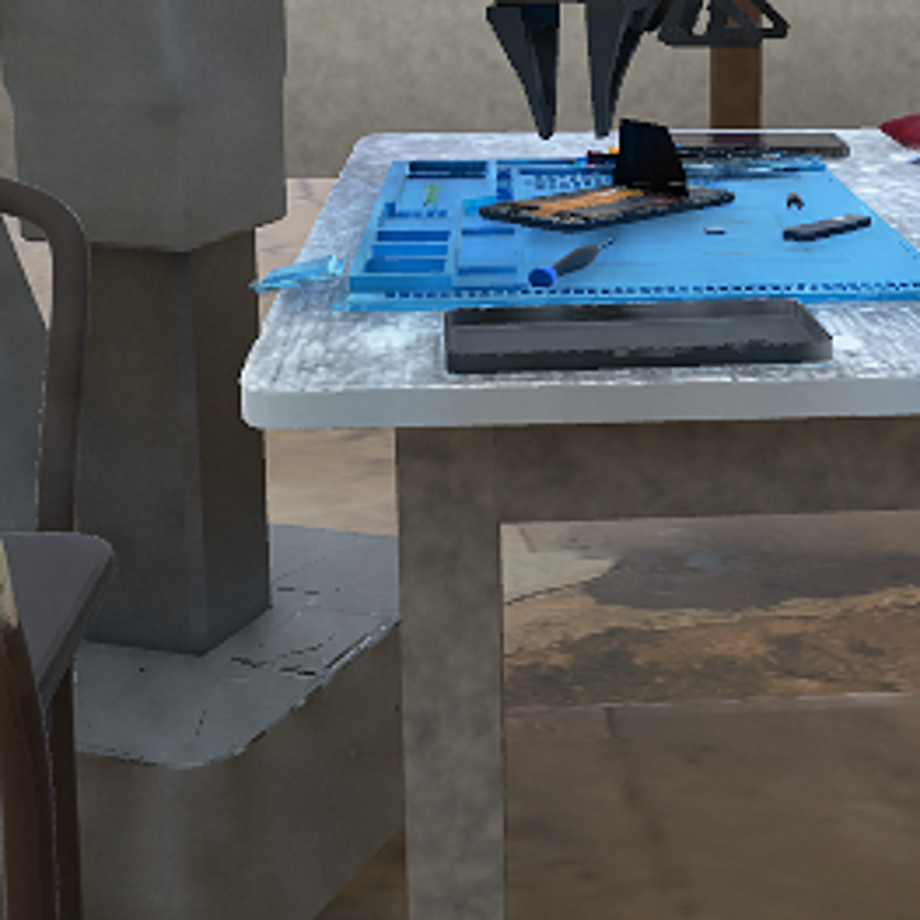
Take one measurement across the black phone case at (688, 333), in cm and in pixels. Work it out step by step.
Real size: about 17.3 cm
Endpoints: (444, 341), (825, 329)
Size in the image = sqrt((825 - 444)^2 + (341 - 329)^2) = 381 px
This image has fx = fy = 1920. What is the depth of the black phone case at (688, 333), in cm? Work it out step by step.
Distance = focal length * real size / size in the image = 1920 * 17.3 / 381 = 87.2 cm
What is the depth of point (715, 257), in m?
1.050
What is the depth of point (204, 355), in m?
1.568
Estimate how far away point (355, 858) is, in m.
1.606
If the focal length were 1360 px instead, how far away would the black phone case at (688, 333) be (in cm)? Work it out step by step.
Distance = focal length * real size / size in the image = 1360 * 17.3 / 381 = 61.8 cm
